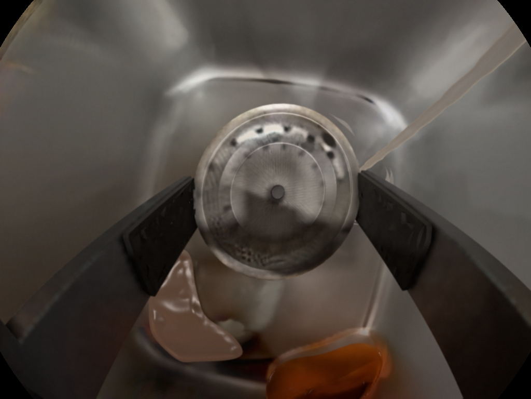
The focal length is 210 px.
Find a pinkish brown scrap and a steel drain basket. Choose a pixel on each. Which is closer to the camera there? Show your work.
Pinkish brown scrap: at (171, 330), depth ~ 21.5 cm
Steel drain basket: at (257, 215), depth ~ 9.8 cm
Comparison: 9.8 < 21.5
Answer: steel drain basket
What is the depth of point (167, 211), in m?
0.066
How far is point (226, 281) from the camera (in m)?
0.228
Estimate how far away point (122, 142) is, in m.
0.193
